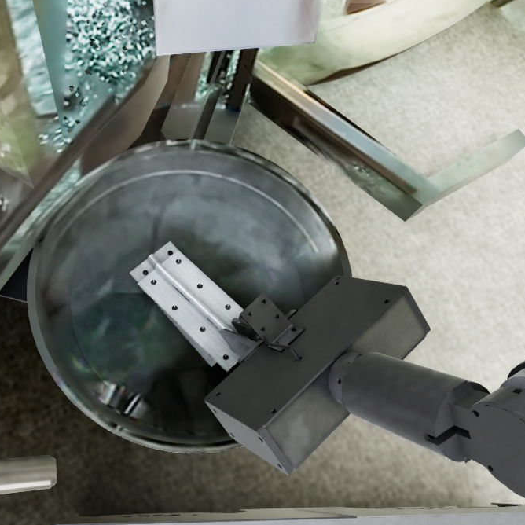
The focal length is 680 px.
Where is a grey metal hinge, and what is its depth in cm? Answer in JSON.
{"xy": [218, 313], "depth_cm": 65.9}
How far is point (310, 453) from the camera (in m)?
0.47
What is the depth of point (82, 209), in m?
0.69
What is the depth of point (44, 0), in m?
0.63
